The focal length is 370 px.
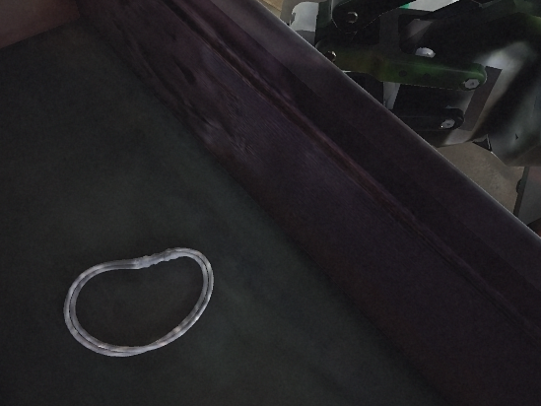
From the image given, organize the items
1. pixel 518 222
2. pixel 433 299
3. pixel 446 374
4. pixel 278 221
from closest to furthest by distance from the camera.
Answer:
pixel 518 222 < pixel 433 299 < pixel 446 374 < pixel 278 221

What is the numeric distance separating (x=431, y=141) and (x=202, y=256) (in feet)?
0.430

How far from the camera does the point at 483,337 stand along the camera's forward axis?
0.116 metres

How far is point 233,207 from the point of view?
0.180m

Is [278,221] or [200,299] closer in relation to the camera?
[200,299]

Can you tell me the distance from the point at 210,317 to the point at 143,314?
0.089 feet

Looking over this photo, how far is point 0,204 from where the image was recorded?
162mm

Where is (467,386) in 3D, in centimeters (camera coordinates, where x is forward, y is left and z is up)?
(13.9, -7.1, -6.6)

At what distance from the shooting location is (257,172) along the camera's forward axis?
0.164 meters

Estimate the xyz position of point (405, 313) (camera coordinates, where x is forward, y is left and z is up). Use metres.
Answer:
(0.141, -0.050, -0.041)

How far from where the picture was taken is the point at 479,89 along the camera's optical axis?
158 mm

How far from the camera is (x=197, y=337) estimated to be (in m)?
0.152

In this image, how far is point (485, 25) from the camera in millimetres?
136

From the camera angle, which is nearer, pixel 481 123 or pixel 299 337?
pixel 299 337

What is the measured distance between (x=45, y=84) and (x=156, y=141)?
0.069 metres

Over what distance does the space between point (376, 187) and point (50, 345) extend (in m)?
0.133

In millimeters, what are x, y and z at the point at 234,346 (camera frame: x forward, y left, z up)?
(153, 15, -58)

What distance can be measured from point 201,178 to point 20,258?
84 millimetres

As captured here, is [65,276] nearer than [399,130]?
No

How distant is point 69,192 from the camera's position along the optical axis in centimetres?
17.0

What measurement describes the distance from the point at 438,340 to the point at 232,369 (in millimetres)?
78

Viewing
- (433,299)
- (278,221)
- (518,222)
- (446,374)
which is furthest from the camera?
(278,221)

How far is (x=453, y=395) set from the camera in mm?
150
